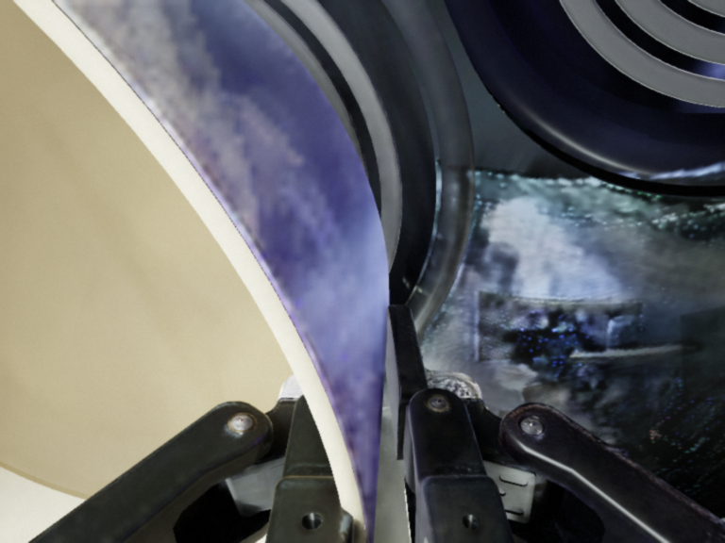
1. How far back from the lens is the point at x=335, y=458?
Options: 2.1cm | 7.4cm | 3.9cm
7.4cm
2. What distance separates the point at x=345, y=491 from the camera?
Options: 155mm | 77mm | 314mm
77mm
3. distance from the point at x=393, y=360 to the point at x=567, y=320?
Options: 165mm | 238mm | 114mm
114mm
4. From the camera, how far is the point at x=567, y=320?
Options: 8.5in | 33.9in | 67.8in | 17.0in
8.5in
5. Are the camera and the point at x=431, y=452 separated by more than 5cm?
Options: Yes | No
Yes
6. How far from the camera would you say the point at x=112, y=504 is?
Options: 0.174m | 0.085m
0.085m
